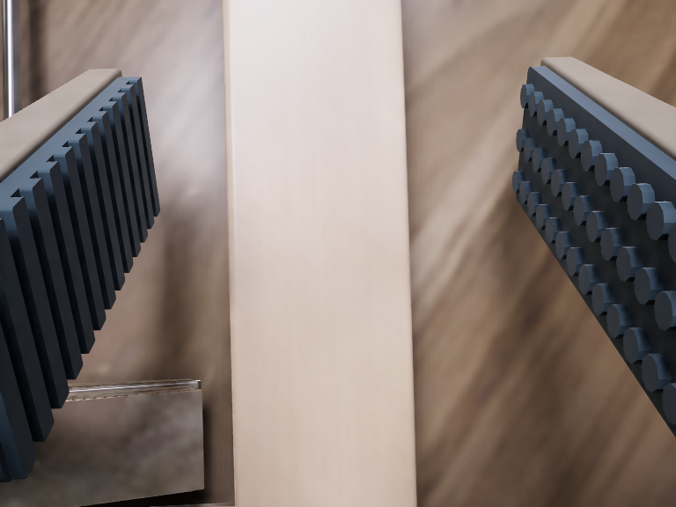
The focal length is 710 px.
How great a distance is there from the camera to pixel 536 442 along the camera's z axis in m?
0.122

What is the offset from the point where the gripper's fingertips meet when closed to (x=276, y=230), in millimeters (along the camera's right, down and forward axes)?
(-9, 13, 9)

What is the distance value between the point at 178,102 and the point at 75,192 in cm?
6.1

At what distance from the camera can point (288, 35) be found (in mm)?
111

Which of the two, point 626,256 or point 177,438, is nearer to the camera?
point 626,256

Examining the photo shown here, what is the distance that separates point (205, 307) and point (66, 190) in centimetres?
5.8

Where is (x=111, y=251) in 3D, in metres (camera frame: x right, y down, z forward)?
(-0.025, 0.000, 0.078)

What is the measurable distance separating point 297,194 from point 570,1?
0.203 feet

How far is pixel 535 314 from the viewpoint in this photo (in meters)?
0.123

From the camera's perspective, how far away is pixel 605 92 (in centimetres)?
7.7

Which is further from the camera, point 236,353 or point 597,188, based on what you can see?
point 236,353

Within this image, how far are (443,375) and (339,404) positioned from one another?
22 mm

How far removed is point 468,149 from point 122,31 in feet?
0.210

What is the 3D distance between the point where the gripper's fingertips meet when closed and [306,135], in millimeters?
11

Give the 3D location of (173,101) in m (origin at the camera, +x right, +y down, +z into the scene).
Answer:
(-0.029, -0.026, 0.124)

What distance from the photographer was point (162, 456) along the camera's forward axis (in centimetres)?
11.1

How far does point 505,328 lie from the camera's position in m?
0.123

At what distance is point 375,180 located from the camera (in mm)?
111

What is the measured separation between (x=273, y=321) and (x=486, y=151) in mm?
48

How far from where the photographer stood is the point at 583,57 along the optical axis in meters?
0.126

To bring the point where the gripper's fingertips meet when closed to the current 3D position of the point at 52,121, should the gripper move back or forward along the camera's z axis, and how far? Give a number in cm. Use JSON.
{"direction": "back", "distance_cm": 2.9}

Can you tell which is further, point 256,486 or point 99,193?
point 256,486

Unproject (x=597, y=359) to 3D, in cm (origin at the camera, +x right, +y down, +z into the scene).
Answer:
(4.5, 1.8, 12.3)

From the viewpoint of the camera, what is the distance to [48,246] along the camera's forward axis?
0.197 feet

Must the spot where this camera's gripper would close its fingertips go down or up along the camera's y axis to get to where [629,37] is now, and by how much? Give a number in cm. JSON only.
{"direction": "up", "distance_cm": 2.1}
